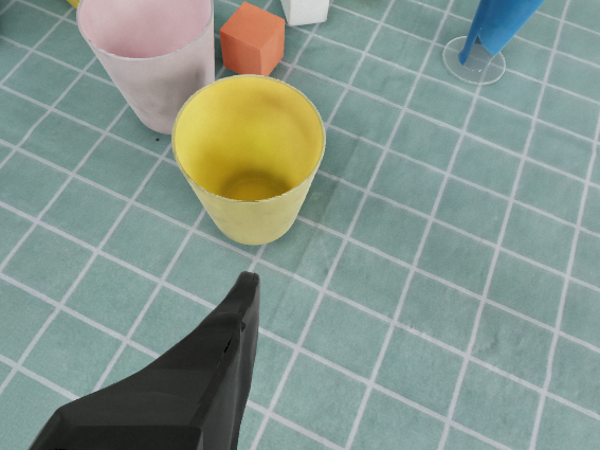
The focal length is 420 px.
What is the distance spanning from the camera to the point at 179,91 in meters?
0.26

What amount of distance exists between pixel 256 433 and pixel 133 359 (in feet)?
0.27

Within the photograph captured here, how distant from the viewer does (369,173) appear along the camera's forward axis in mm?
301

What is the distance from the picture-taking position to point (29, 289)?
25.3cm

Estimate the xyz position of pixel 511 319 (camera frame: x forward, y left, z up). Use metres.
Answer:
(0.265, -0.132, -0.059)

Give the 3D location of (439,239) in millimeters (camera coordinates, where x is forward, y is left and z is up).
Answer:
(284, -94, -10)

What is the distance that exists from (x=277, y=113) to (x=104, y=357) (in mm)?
174

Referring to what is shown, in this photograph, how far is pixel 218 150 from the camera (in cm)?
25.9

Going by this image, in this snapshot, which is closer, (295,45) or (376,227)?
(376,227)

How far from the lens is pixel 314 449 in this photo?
0.23 metres

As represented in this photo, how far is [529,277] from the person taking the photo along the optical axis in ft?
0.91

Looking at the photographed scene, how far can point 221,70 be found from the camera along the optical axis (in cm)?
33.0

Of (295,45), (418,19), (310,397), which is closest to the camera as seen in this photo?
(310,397)

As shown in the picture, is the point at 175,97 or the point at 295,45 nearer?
the point at 175,97

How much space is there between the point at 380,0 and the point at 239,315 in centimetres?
36.7

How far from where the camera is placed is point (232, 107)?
238 mm

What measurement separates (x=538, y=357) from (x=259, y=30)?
28.4 centimetres
